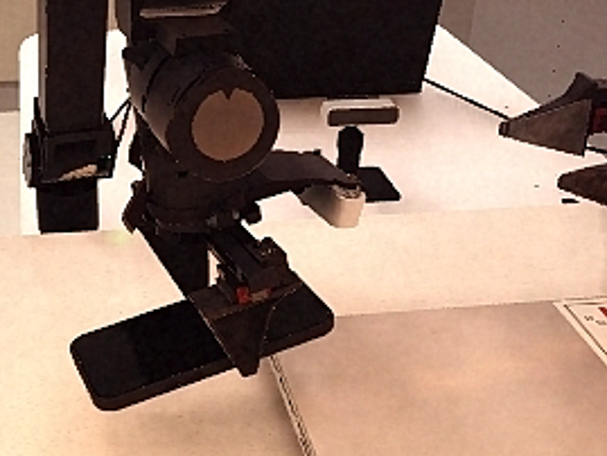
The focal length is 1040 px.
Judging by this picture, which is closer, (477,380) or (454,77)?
(477,380)

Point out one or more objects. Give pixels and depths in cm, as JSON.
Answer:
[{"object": "black phone", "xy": [159, 360], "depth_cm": 64.6}, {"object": "closed laptop", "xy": [574, 416], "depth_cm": 68.9}]

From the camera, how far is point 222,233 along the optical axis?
0.609 metres

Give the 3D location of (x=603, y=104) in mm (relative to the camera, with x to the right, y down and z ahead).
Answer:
(229, -95, 829)

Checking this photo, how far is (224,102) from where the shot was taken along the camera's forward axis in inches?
20.21

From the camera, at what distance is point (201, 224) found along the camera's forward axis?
23.88 inches

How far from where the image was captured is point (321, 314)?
0.670 m

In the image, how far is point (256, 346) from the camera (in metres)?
0.639

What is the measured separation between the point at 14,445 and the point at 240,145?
10.62 inches

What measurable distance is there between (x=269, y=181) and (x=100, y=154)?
13.66 inches

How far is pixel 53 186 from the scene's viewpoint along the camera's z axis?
0.965 m

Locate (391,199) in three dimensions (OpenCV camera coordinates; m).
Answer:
(0.093, -0.030, 1.128)

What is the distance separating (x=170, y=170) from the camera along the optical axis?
59.0 centimetres

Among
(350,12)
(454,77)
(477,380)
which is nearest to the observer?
(477,380)

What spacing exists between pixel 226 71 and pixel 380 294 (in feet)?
1.268

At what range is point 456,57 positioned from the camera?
1588 millimetres

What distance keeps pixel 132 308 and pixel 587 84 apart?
38.8 centimetres
